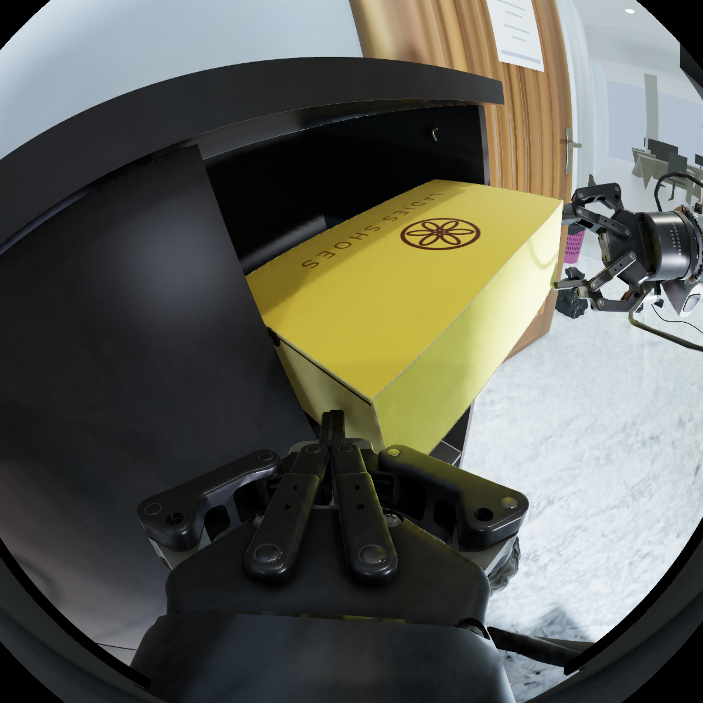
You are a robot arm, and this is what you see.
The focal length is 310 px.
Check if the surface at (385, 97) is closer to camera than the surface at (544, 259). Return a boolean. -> true
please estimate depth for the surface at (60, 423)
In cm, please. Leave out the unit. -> 9.4
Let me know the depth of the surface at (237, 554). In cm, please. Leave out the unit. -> 6.7
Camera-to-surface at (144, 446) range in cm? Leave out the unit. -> 13.1
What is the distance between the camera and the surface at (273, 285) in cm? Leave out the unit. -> 21.0
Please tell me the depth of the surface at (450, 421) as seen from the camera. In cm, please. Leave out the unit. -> 19.8
